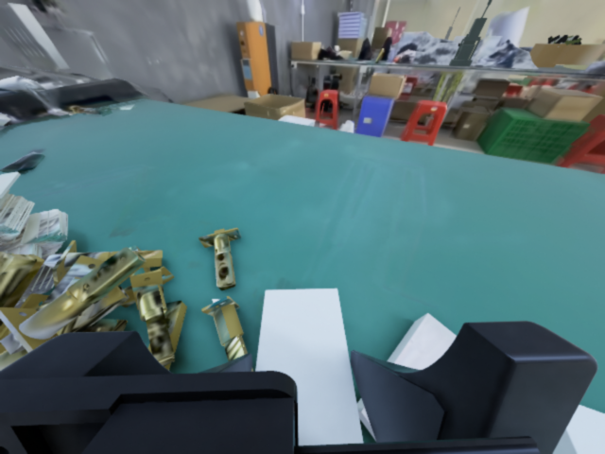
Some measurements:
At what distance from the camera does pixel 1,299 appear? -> It's 15.5 centimetres away.
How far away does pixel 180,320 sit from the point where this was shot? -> It's about 20.0 centimetres away.
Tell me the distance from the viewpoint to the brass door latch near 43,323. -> The camera is 14.0 centimetres from the brass door latch near 43,323.
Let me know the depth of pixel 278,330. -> 14.7 centimetres from the camera.
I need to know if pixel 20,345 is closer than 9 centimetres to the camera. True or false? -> false
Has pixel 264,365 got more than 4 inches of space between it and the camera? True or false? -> true
